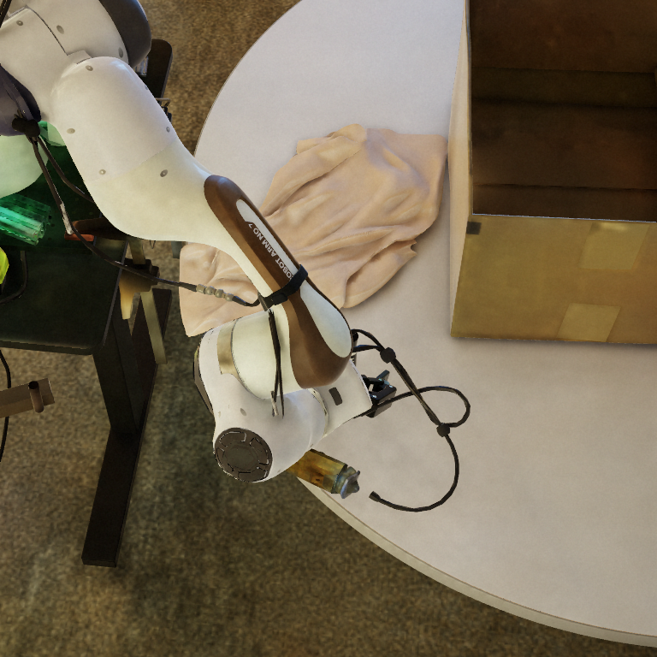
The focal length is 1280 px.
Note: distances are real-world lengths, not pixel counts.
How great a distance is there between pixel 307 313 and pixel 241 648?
1.102 m

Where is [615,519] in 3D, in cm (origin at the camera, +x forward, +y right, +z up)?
(163.8, 36.7, -24.5)

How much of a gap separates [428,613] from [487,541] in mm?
748

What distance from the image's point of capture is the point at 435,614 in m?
2.323

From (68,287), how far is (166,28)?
1.537 m

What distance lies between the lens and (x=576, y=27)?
6.265 feet

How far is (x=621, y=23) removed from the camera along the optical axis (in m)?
1.901

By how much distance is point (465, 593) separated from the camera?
160.2 cm

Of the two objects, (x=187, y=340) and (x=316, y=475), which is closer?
(x=316, y=475)

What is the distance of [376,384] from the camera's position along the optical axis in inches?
64.11

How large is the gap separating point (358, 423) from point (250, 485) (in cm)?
79.6

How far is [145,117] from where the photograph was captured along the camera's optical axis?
4.268ft

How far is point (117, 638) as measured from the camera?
2.287m

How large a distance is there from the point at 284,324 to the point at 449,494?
1.114 ft

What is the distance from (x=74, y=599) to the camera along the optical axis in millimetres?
2328

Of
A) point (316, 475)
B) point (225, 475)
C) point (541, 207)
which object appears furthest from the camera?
point (225, 475)

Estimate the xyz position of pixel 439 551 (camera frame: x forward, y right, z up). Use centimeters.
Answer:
(160.9, 13.9, -28.0)

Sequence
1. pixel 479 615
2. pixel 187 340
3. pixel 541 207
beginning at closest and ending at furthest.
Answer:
pixel 541 207 < pixel 479 615 < pixel 187 340

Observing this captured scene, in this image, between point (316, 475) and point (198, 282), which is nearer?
point (316, 475)

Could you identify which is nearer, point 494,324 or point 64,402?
point 494,324

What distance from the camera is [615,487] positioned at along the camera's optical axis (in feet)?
5.461

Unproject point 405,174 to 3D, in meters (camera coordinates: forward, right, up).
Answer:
(1.934, 0.117, 0.232)

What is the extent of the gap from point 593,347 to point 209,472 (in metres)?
0.951
